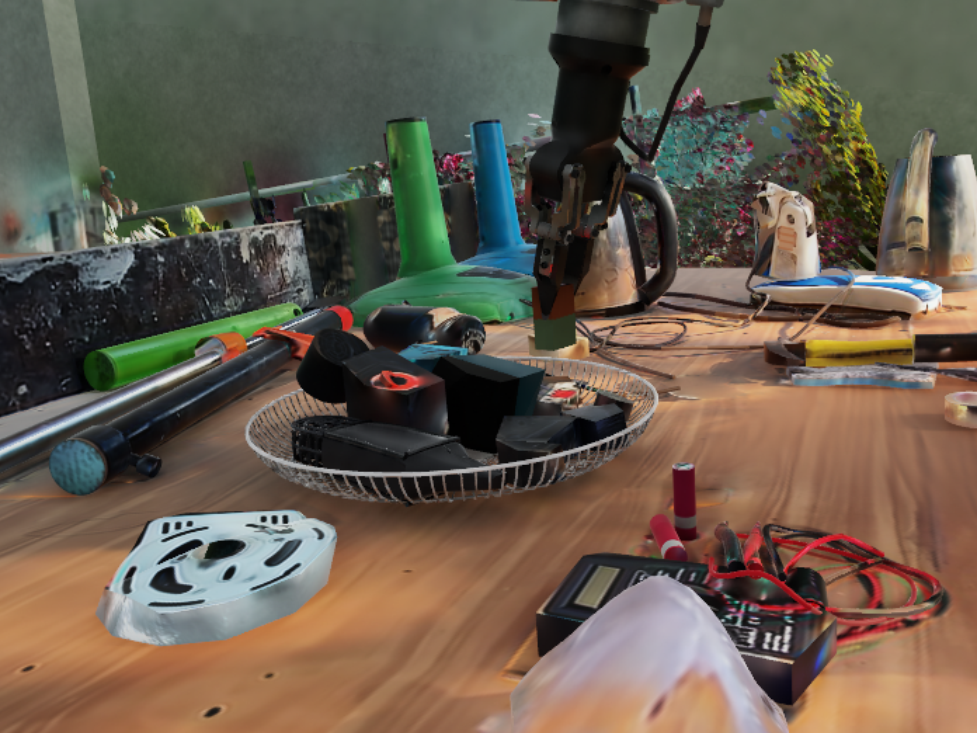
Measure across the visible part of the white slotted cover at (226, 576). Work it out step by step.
Actual size ≈ 13.1 cm
Opposite edges: (108, 582), (329, 572)
Apparent size = √((329 − 108)² + (582 − 572)²) = 221 px
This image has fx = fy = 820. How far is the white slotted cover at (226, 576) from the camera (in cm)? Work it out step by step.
Depth = focal length × actual size ÷ apparent size = 820 × 13.1 ÷ 221 = 48.6 cm
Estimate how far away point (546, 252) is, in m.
0.584
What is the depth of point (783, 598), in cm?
41.5
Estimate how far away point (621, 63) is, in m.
0.533
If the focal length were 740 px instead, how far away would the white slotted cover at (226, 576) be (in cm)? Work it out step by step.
Depth = focal length × actual size ÷ apparent size = 740 × 13.1 ÷ 221 = 43.9 cm
